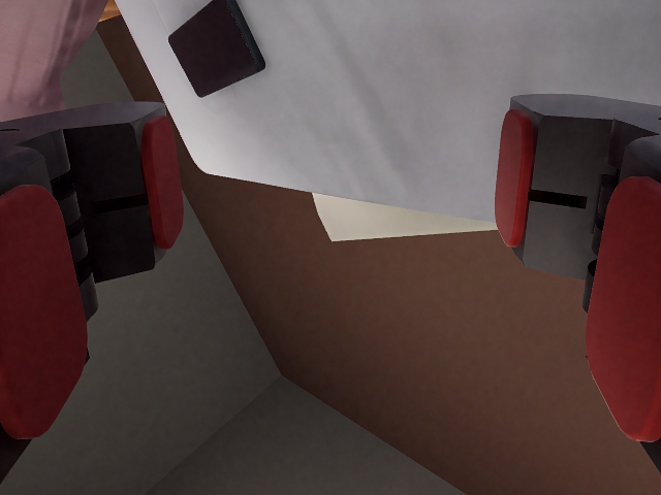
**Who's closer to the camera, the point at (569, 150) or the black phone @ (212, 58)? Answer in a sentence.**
Checking the point at (569, 150) against the black phone @ (212, 58), the one with less depth is the point at (569, 150).

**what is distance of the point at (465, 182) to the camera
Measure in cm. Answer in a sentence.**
The camera sees the point at (465, 182) at a depth of 38.7 cm.

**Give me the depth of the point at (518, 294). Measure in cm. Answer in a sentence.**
The camera is separated from the point at (518, 294) by 157.0 cm.

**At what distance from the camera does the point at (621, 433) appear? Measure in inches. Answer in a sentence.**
Relative to the camera, the point at (621, 433) sits at a depth of 62.3 in.

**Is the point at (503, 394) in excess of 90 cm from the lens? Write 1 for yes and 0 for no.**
1

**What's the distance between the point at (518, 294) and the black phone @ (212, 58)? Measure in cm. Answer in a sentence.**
A straight line from the point at (518, 294) to the black phone @ (212, 58) would be 128.2 cm long.

